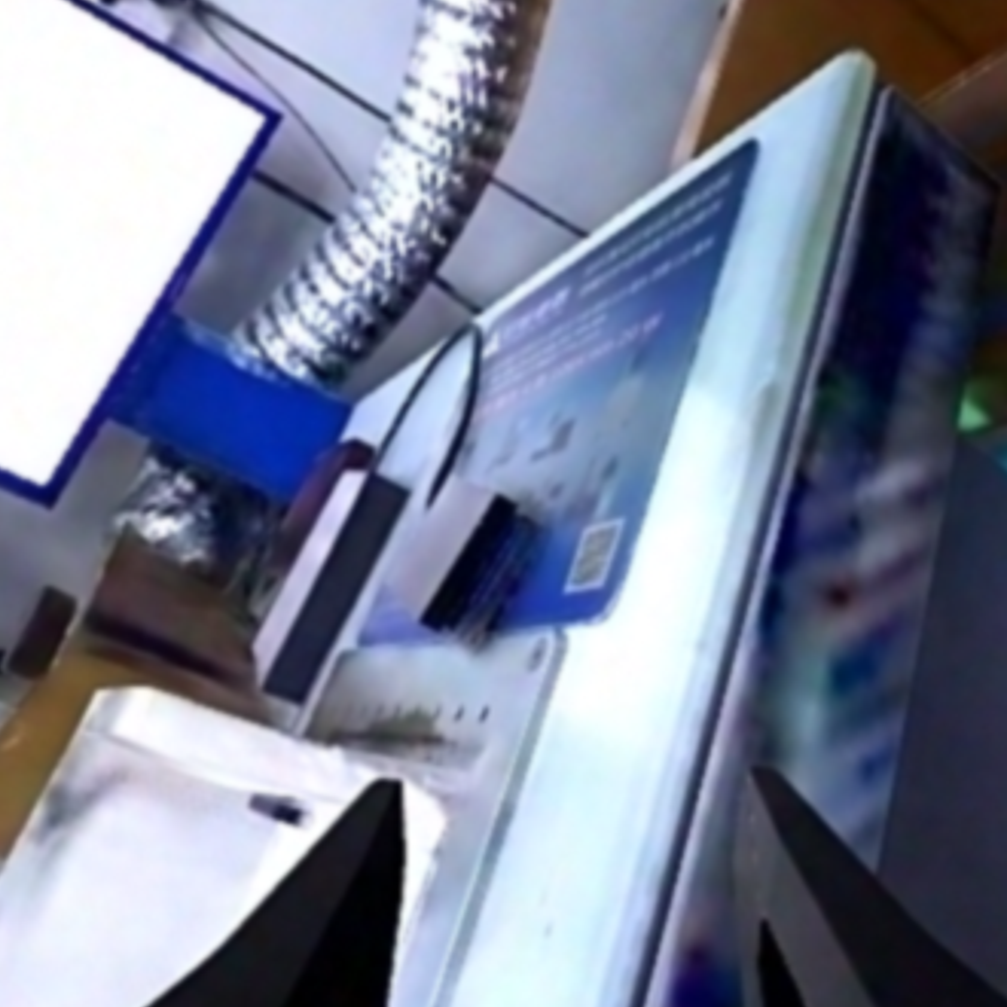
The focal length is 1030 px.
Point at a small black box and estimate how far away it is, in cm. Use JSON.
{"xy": [440, 566], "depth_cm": 46.3}
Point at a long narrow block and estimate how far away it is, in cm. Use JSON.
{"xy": [343, 535], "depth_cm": 67.0}
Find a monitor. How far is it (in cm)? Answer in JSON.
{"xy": [50, 267], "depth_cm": 85.6}
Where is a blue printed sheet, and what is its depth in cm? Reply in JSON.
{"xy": [590, 373], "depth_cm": 51.9}
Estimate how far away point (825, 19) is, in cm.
95.2
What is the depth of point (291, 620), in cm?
66.7
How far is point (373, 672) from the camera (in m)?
0.556
